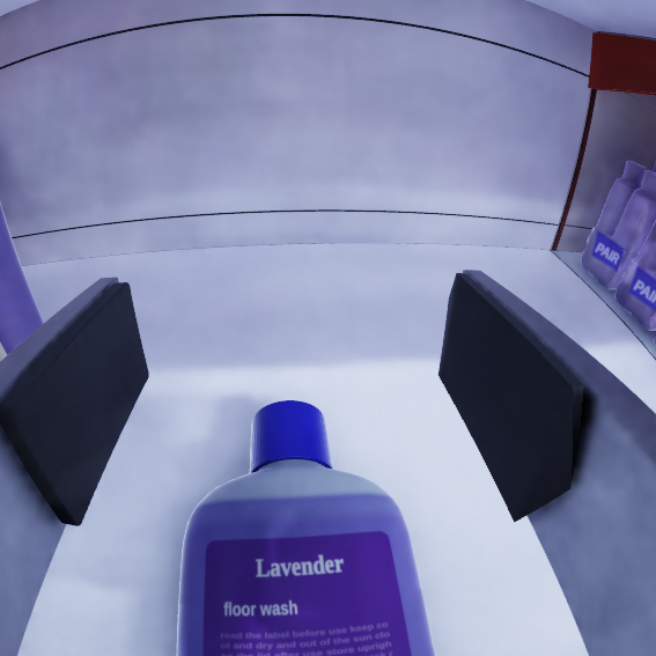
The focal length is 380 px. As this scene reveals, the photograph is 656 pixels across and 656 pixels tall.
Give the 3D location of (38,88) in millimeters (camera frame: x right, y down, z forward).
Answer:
(-280, -239, 243)

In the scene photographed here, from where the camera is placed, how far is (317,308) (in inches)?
12.33

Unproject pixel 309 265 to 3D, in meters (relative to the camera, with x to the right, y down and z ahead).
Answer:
(-0.018, -0.061, 0.369)

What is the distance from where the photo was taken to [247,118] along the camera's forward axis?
0.313 meters

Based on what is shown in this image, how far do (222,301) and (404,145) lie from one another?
0.236 metres

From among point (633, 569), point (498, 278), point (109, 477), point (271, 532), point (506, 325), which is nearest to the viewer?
point (633, 569)

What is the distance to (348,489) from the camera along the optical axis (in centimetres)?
13.8

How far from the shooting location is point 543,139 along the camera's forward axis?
0.354 metres

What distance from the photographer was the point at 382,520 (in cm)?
13.0

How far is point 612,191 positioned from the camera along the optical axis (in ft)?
1.170

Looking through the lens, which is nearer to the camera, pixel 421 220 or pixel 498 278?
pixel 498 278

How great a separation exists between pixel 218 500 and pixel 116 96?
355 millimetres

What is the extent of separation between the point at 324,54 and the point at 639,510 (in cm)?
37.2

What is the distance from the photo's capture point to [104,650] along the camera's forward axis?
0.342ft

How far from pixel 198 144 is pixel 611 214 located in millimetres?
475

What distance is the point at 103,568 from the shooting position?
0.136 m

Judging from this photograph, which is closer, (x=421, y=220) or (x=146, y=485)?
(x=146, y=485)

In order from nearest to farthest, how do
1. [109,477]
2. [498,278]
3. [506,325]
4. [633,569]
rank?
[633,569]
[506,325]
[109,477]
[498,278]

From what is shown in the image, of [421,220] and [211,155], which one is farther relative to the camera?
[421,220]

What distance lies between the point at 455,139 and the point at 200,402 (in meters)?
0.347

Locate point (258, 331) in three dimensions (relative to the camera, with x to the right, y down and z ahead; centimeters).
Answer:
(-5.3, 0.3, 28.6)

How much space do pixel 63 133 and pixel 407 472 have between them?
1.383ft

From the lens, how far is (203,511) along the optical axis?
12.8 centimetres
